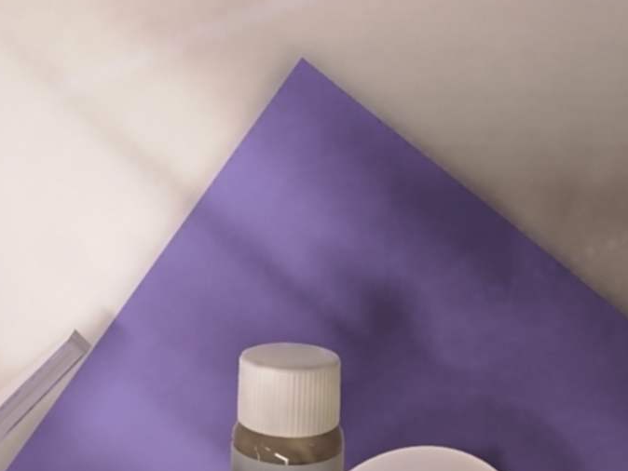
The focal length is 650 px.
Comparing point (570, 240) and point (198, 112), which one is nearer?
point (198, 112)

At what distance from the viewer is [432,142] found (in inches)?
9.75

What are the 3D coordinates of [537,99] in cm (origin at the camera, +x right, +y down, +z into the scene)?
(8.3, -5.1, 25.3)

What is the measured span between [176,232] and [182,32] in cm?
6.9

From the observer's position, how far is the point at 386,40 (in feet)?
0.784

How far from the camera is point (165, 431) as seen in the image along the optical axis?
23.9 cm

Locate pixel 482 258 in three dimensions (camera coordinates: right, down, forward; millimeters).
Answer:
(63, 9, 254)

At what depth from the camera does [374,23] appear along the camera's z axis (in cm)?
23.7

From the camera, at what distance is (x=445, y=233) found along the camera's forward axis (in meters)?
0.249

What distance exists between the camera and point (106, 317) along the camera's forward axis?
232 millimetres

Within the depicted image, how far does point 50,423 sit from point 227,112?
0.131 m

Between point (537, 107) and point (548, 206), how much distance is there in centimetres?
3.8

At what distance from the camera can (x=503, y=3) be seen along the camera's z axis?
0.246 metres

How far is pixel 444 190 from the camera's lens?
24.7 centimetres

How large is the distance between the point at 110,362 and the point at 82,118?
8.8 cm

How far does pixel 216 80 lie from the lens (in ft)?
0.752

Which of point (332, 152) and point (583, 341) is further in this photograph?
point (583, 341)

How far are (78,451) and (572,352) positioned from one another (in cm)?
19.6

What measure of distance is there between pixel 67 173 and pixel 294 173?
0.264 feet

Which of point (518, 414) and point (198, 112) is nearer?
point (198, 112)

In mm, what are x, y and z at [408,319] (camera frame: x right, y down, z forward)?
(36, 32, 252)
